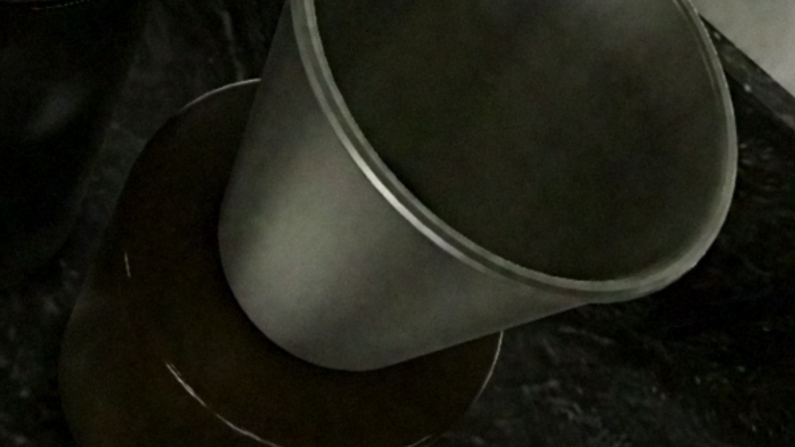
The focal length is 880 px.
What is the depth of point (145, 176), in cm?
20.7
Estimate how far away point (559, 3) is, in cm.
18.3
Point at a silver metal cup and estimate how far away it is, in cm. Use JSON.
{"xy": [492, 188], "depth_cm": 21.5}
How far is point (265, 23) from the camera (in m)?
0.38
